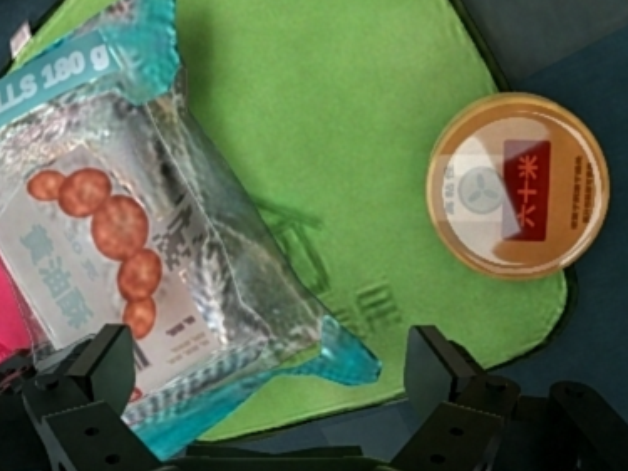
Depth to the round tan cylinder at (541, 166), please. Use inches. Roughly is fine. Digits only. 7
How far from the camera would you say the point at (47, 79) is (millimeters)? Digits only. 201
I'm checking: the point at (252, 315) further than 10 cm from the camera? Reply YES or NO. YES
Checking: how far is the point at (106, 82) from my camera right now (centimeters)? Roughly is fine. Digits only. 20
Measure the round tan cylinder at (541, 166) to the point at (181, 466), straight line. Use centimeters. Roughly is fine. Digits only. 17
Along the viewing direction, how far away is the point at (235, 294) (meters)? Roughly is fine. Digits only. 0.23
